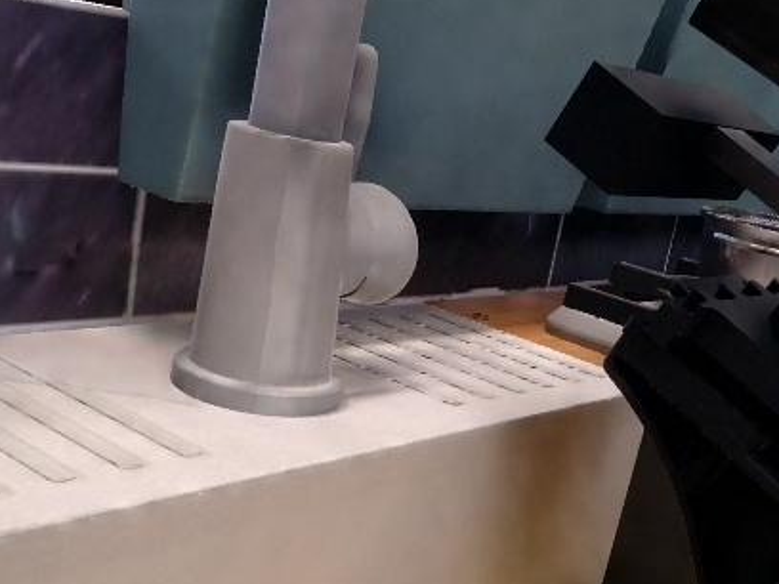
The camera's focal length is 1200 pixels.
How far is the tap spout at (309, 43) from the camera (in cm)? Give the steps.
Real size ≈ 2.5 cm
Edge pixels: (261, 35), (356, 51)
Size in the image = √((356 − 261)² + (51 − 35)²) = 96 px
Distance = focal length × real size / size in the image = 1200 × 2.5 / 96 = 31.2 cm
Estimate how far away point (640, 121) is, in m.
0.311
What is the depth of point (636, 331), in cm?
32.6
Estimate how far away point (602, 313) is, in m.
0.495
